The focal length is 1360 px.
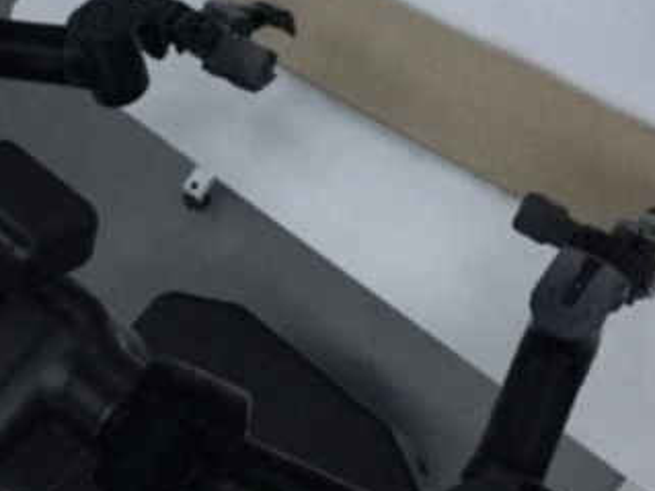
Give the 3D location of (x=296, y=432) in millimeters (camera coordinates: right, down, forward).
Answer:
(-52, 314, 2283)

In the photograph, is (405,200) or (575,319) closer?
(575,319)

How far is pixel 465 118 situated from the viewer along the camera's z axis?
1844 millimetres

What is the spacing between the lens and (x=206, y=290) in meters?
2.716

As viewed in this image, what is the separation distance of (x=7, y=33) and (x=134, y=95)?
0.176 metres

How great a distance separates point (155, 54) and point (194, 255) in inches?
42.59

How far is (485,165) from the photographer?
5.955ft

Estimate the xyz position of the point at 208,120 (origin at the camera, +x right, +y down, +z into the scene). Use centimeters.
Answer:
(-17.0, -17.9, 194.1)

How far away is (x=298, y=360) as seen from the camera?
231.6 cm

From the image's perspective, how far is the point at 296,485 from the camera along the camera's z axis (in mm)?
1292

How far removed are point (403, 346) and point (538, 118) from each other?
0.865 m

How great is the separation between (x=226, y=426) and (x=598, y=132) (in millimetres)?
771

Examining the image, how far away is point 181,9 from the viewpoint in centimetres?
168.5

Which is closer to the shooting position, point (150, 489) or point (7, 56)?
point (150, 489)

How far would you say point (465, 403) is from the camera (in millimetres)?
2543

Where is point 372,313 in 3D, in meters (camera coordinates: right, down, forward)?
(0.087, 0.131, 2.629)

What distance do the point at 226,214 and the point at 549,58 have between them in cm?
104.7

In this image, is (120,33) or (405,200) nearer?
(120,33)

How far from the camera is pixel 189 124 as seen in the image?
1.946m

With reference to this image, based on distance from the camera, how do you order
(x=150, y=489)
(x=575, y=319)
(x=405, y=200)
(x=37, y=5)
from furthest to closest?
(x=37, y=5) > (x=405, y=200) > (x=575, y=319) > (x=150, y=489)

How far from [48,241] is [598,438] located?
0.804m

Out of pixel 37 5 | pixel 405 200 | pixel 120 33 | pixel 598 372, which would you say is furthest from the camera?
pixel 37 5

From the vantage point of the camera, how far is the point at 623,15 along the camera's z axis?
6.048ft
